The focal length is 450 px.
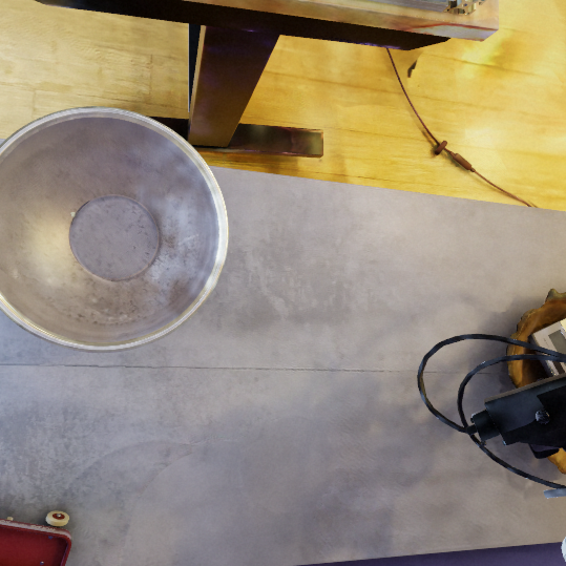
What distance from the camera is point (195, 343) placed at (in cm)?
48.7

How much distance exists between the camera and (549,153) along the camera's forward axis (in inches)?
59.98

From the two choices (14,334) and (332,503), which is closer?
(14,334)

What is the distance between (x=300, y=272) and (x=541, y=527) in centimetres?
47.4

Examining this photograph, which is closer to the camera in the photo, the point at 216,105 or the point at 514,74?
the point at 216,105

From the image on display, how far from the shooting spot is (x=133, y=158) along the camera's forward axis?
413 millimetres

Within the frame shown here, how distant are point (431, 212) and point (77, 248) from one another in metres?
0.41

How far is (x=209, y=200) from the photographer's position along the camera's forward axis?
0.40 m

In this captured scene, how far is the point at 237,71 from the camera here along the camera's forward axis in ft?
2.27

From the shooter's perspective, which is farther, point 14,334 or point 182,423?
point 182,423

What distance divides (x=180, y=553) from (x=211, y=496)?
0.218 feet

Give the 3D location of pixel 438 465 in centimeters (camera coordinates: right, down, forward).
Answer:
(19.3, 22.6, 56.6)

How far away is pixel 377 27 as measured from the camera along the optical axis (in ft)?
1.83

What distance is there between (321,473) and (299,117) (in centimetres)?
104.4

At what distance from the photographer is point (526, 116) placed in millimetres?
1497

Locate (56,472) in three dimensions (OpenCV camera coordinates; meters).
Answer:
(-0.229, 0.190, 0.454)

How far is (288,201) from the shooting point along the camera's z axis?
0.51 metres
